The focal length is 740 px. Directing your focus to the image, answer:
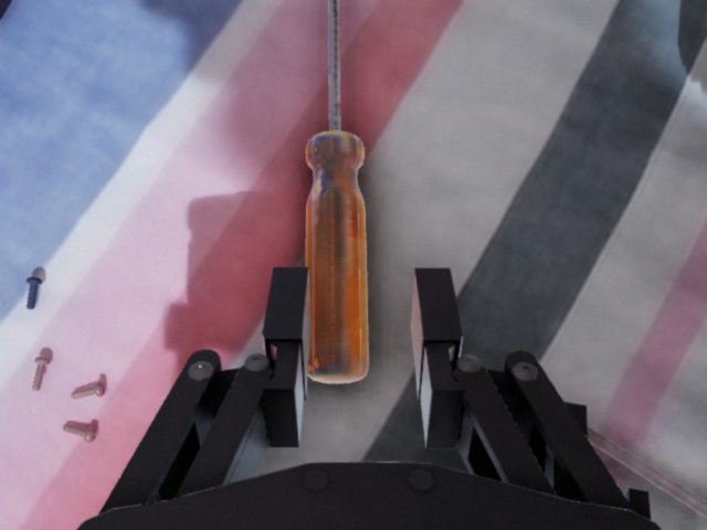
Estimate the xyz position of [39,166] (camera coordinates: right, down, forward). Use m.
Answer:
(-0.084, -0.026, 0.198)

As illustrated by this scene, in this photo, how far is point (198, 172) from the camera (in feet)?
0.651

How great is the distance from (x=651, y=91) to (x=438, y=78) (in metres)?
0.060

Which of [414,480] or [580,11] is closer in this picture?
[414,480]

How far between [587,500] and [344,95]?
12.9 cm

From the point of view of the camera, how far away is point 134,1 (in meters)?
0.212

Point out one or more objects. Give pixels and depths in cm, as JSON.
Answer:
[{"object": "orange screwdriver", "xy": [343, 239], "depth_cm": 17.7}]

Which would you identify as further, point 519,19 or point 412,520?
point 519,19

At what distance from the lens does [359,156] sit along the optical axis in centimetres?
18.8

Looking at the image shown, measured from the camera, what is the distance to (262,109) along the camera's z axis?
204 mm

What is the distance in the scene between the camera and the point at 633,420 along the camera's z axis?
0.601 ft

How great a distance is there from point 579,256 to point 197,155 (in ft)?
0.345

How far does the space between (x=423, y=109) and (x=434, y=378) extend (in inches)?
3.78

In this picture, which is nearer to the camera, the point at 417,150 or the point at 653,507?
the point at 653,507

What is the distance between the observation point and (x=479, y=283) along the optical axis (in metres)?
0.192

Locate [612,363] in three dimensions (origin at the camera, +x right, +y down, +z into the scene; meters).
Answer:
(0.066, 0.025, 0.189)

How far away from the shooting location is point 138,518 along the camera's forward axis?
0.351 ft

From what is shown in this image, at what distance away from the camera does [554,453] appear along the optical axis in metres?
0.123
